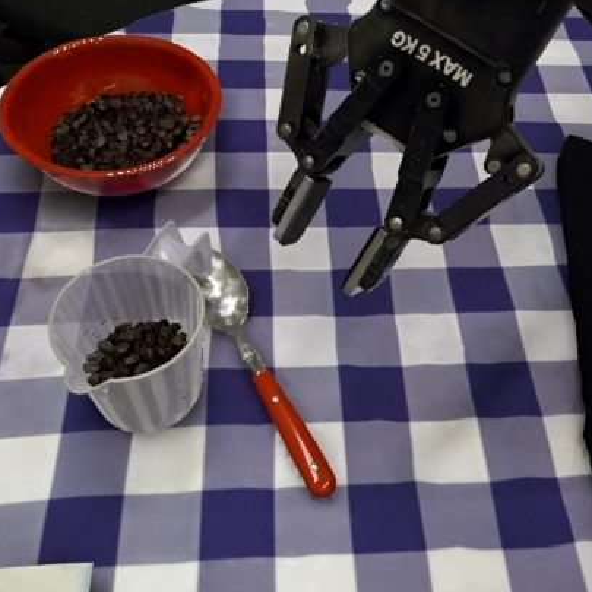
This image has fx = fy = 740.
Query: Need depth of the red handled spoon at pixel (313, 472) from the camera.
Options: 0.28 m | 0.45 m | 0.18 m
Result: 0.45 m
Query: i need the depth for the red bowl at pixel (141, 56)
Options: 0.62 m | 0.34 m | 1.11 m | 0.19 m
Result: 0.62 m
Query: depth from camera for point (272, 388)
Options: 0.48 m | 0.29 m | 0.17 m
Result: 0.48 m
